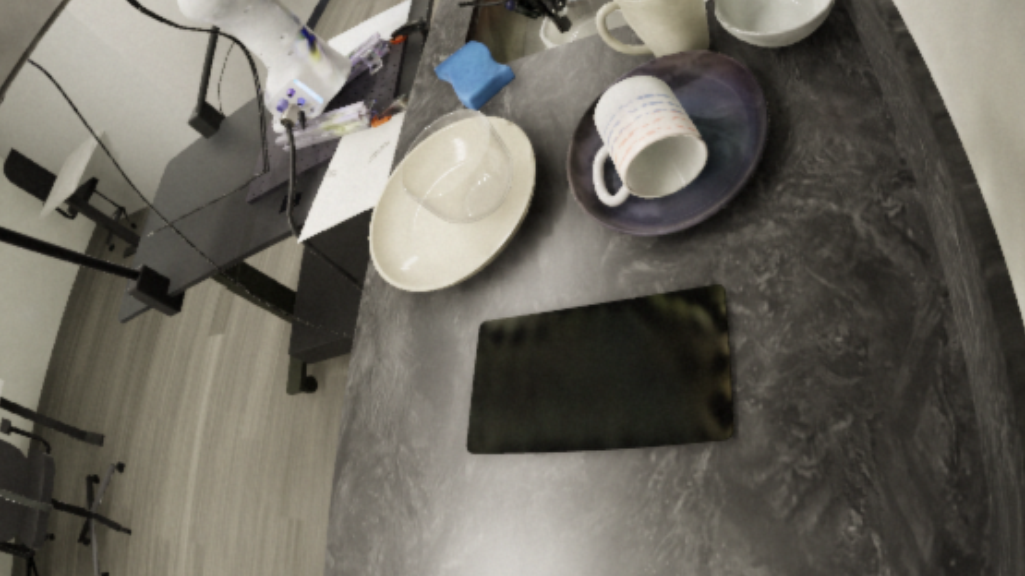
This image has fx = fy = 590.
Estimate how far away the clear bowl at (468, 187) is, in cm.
59.6
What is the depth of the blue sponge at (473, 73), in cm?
78.7
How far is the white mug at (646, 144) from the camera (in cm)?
54.7
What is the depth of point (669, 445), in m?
0.45
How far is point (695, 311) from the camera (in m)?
0.49
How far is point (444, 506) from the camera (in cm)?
49.7
